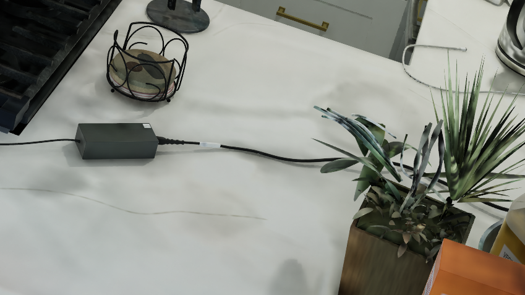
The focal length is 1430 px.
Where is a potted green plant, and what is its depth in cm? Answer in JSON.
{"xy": [382, 226], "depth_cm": 180.6}
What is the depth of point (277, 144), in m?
2.19
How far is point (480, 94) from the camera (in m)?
2.48
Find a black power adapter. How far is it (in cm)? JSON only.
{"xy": [119, 134], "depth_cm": 205.4}
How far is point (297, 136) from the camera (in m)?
2.22
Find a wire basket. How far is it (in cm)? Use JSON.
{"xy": [119, 47], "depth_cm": 216.7}
